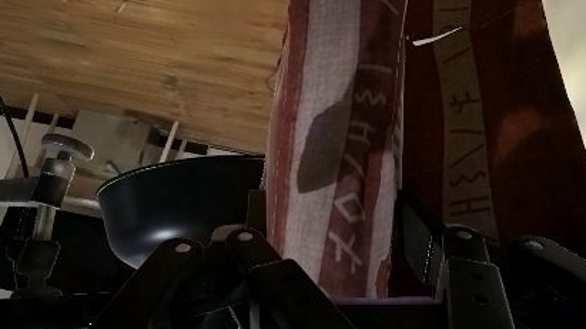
Prompt: Checking alignment with pixel x=408, y=13: does the arm go left or right?
Response: right

Prompt: Side of pixel x=381, y=101 with respect to the end effector: left or right?
Response: right

Prompt: Where does pixel x=468, y=16 sit laterally compared with the fingertips? (Unit: meters) Digits only. Count right as positive.
Response: 0.098

Prompt: Tell me the along-axis distance from the gripper's tips to pixel x=468, y=16. (Unit: meters) Digits only.
Response: 0.102

Prompt: How far is pixel x=408, y=13 from where the picture was taken? (Unit: meters) Digits only.
Response: 0.272

Prompt: Along the approach direction, how far is pixel x=381, y=101 past the fingertips? (Unit: meters) Digits only.
Response: 0.012

Prompt: in the cam frame, jaws up or down toward pixel x=468, y=16
Response: up

Prompt: Determine, in the wrist camera frame, whether the TCP must shift up or down to point straight at pixel x=408, y=13.
Response: up

